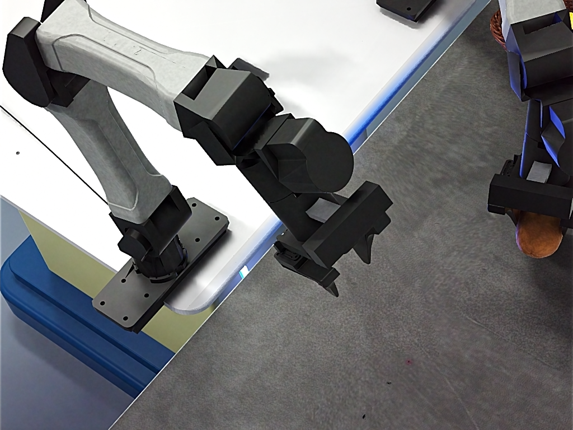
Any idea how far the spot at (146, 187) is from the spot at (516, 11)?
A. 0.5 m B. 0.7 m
A
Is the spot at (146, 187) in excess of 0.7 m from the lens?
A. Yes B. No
A
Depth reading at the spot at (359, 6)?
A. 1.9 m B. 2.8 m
A
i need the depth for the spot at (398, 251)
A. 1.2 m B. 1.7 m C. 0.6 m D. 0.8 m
B
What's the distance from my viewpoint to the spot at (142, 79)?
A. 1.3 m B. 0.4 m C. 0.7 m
A
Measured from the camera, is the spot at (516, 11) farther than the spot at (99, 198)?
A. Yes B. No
B
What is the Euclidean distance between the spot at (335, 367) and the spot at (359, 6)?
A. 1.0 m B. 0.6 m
B
